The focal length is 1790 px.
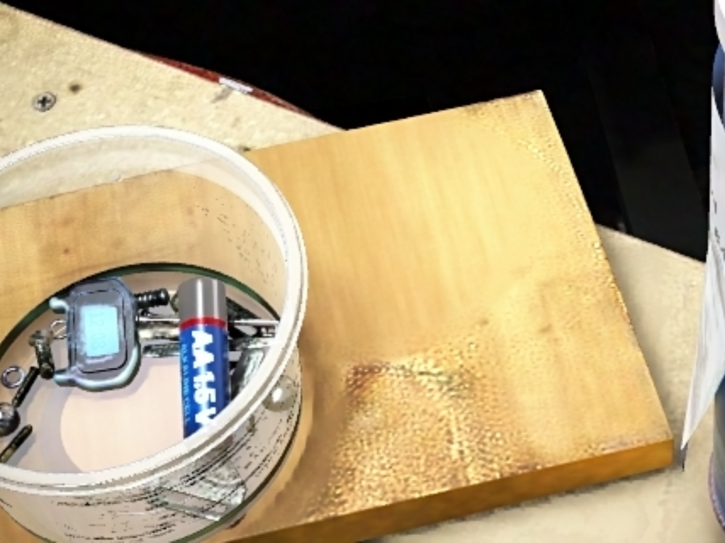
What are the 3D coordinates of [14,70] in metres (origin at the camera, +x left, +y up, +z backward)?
(0.124, 0.072, -0.639)

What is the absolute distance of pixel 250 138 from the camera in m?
0.607

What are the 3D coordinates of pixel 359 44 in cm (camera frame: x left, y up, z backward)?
(0.4, 23.4, -185.1)

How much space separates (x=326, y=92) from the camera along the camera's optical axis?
182.0 cm

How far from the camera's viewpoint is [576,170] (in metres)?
1.723

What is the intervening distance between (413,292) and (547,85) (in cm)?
127.5

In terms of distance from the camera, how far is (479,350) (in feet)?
1.722

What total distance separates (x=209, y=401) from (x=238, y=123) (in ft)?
0.464

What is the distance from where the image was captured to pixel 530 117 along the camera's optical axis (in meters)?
0.576

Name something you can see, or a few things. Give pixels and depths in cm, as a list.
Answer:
- digital watch (92, 360): 52.6 cm
- battery (213, 387): 50.3 cm
- black screw (146, 302): 54.0 cm

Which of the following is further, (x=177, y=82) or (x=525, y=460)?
(x=177, y=82)

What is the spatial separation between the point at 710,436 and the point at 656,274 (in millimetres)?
60

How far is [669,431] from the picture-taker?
1.645ft

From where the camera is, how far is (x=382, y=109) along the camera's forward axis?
1.641 m

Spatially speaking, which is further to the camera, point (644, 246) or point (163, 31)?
point (163, 31)

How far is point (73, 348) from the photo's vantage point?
529 mm

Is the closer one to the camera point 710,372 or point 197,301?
point 710,372

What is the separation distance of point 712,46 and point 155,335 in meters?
1.349
